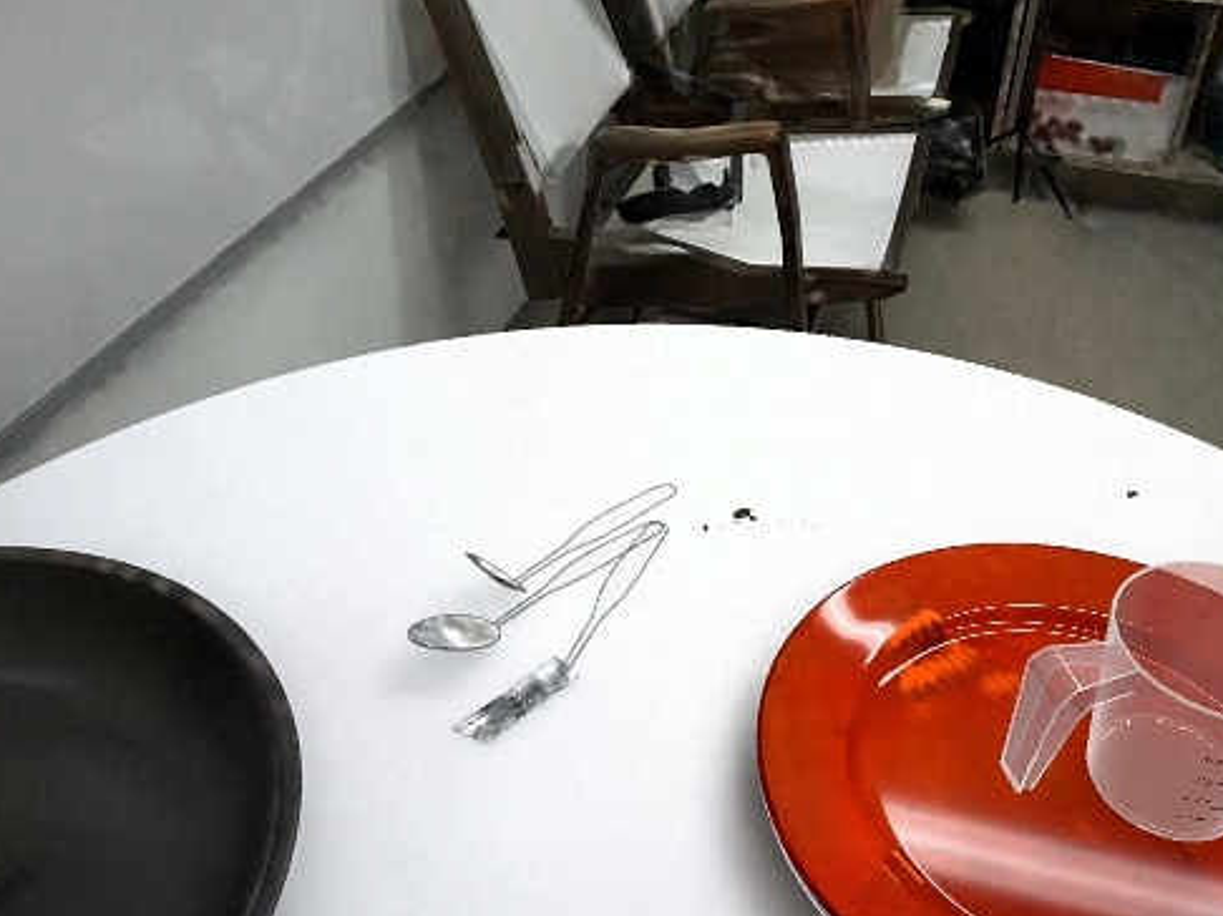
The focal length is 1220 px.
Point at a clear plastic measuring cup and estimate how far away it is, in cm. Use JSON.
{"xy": [1196, 685], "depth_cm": 50.6}
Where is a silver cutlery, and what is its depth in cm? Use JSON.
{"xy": [580, 539], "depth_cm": 61.6}
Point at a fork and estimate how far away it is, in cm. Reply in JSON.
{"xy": [610, 597], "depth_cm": 58.4}
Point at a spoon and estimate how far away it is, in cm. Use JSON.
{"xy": [466, 627], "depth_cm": 56.9}
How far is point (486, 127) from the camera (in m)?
1.471
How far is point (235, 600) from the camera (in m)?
0.583
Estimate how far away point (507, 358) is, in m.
0.754
